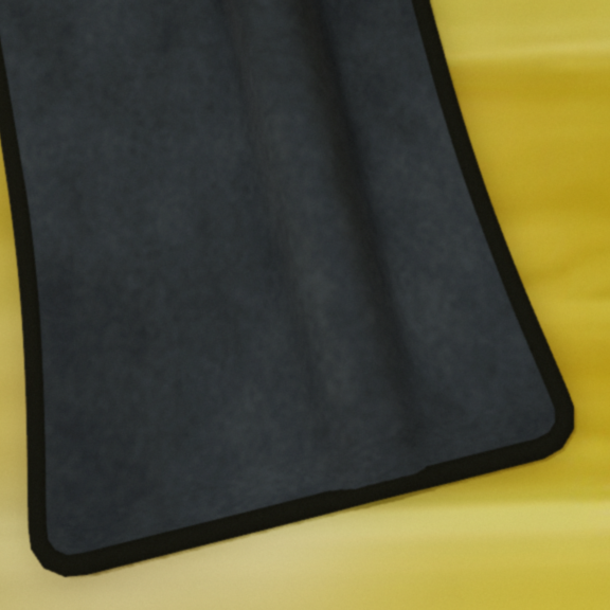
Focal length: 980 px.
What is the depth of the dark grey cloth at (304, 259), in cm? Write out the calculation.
True size ≈ 14.4 cm
Opposite edges: (19, 288), (505, 240)
Apparent size = √((505 - 19)² + (288 - 240)²) = 488 px
Depth = focal length × true size / apparent size = 980 × 14.4 / 488 = 28.9 cm
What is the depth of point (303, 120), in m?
0.281
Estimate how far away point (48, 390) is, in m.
0.279
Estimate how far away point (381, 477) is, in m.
0.271
